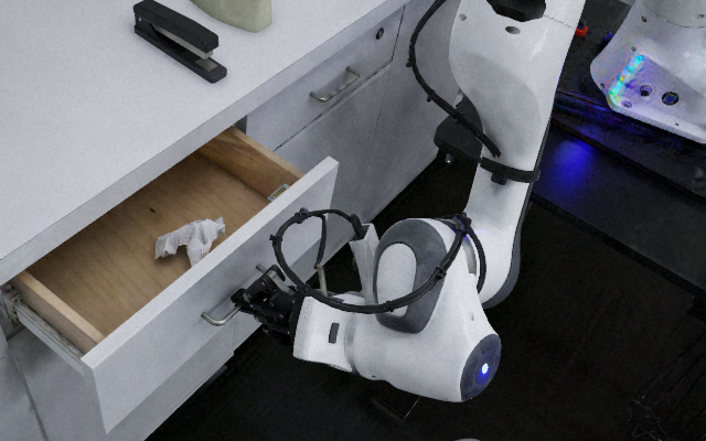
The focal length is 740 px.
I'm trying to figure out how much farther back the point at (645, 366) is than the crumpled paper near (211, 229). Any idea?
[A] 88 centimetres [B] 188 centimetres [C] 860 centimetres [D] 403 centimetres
[A]

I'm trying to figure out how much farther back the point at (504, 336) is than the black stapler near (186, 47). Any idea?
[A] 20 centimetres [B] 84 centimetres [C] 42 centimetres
[B]

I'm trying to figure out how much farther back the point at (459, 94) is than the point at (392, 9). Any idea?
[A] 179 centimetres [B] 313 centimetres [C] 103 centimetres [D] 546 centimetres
[C]

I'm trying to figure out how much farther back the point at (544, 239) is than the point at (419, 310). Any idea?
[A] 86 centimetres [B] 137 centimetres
[B]

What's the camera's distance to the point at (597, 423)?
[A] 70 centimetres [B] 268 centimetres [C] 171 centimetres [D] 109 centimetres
[C]

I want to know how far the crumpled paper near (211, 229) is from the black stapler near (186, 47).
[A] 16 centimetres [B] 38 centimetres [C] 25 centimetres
[C]

